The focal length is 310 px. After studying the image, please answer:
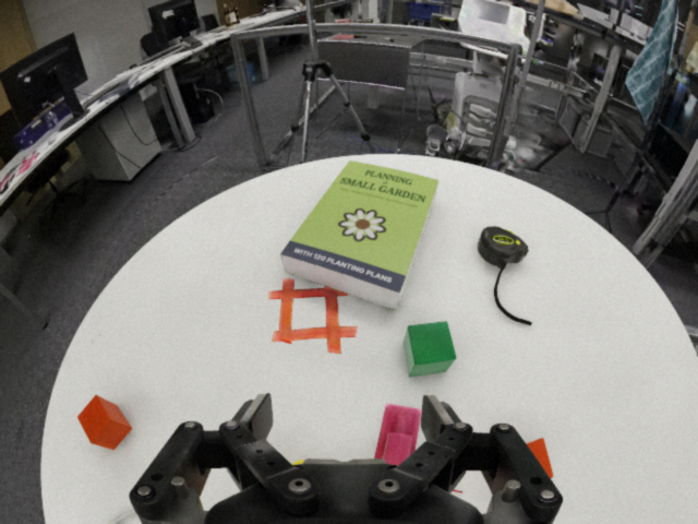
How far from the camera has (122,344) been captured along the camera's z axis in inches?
15.37

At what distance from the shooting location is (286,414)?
337 millimetres

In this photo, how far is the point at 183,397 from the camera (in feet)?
1.13

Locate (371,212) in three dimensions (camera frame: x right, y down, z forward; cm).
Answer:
(3.5, -7.8, 48.5)

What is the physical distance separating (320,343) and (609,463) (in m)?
0.45

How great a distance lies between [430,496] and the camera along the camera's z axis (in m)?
0.08

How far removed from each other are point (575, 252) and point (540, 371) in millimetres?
266

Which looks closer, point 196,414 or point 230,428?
point 230,428

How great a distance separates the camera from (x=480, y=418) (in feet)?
1.05

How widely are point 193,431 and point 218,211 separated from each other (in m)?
0.53

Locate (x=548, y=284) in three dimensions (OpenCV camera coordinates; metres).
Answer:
(0.326, 0.037, 0.437)

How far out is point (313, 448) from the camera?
31.1 centimetres

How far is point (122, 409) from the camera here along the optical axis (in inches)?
12.80

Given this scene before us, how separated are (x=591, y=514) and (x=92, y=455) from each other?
0.68 metres

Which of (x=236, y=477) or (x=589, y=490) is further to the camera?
(x=589, y=490)

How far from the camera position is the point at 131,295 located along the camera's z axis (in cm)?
44.9

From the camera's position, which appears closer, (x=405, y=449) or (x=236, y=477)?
(x=236, y=477)

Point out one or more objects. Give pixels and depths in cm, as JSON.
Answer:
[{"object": "green book", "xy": [368, 255], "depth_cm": 42.6}, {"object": "green cube", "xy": [428, 352], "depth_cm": 33.1}, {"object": "red cube", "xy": [116, 427], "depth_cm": 28.1}, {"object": "black tape measure", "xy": [497, 242], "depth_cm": 44.5}, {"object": "orange red lattice", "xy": [332, 333], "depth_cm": 40.5}]
